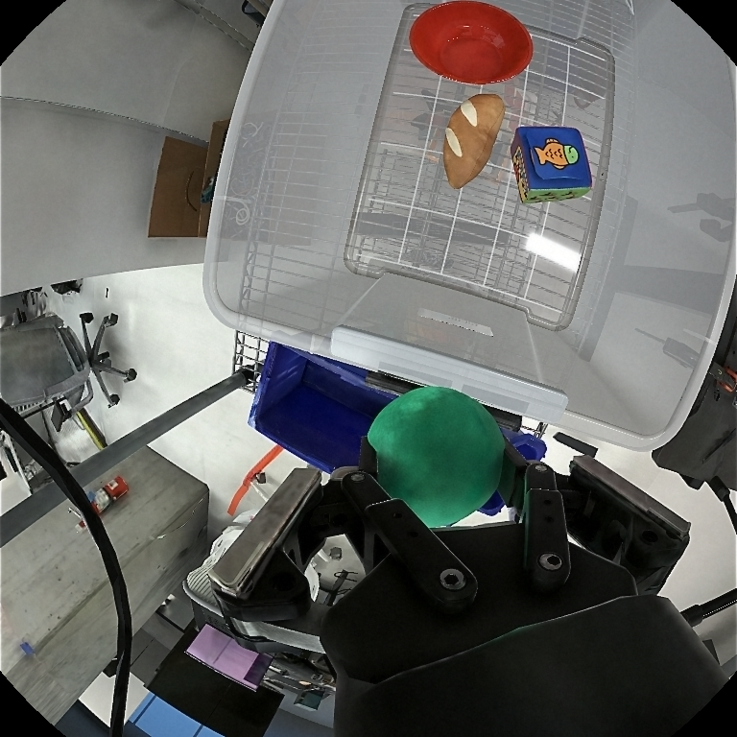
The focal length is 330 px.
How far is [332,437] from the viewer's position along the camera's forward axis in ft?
1.47

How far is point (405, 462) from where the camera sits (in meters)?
0.13

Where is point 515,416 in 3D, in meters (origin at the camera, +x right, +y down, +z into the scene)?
(0.101, 0.033, 0.209)

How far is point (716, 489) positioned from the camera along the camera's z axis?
313mm

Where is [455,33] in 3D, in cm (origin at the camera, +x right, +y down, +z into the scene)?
(12.3, -47.6, 27.9)

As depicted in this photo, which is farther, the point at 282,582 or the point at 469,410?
the point at 469,410

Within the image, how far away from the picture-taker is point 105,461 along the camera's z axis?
0.28 metres

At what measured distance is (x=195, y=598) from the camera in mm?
751

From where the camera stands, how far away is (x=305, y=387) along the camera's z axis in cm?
51.7

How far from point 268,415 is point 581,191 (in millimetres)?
485

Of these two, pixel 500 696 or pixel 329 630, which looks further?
pixel 329 630

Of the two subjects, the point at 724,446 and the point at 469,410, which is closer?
the point at 469,410

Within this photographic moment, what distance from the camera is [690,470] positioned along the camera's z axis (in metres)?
0.35

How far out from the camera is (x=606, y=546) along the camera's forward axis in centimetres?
8.5

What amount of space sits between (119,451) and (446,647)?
407mm

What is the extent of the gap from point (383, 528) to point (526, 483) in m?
0.06

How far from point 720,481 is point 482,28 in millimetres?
824
